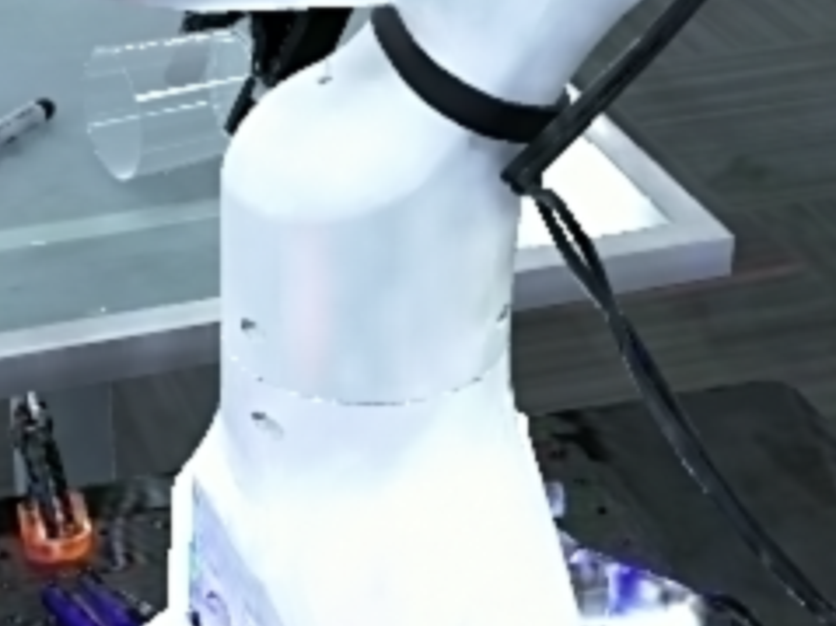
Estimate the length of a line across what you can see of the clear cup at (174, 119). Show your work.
Physical size ≈ 7.7 cm
Edge pixels: (161, 38), (182, 167)
Size in pixels = √((182 − 161)² + (167 − 38)²) = 131 px
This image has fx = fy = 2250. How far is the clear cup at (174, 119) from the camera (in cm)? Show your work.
Depth = focal length × physical size / size in pixels = 2250 × 7.7 / 131 = 132.3 cm
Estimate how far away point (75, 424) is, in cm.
156.1
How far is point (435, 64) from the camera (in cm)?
76.7
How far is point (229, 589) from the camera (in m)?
0.858
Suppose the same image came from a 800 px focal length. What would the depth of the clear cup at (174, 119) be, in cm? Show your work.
Depth = focal length × physical size / size in pixels = 800 × 7.7 / 131 = 47.0 cm
